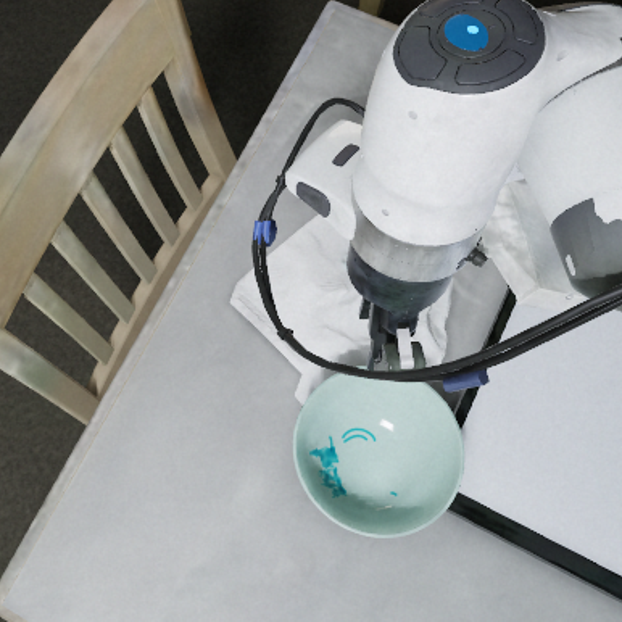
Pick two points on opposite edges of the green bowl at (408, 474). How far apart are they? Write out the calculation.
Actual span ≈ 14.9 cm
Opposite edges: (293, 448), (463, 467)
Apparent span = √((463 - 293)² + (467 - 448)²) = 171 px
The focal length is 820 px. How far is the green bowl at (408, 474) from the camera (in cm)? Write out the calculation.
Depth = focal length × actual span / apparent span = 820 × 14.9 / 171 = 71.5 cm
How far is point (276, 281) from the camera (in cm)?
86.3
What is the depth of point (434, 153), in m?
0.42
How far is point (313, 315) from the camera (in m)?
0.85
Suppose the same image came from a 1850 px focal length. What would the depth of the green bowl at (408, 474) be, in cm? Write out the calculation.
Depth = focal length × actual span / apparent span = 1850 × 14.9 / 171 = 161.2 cm
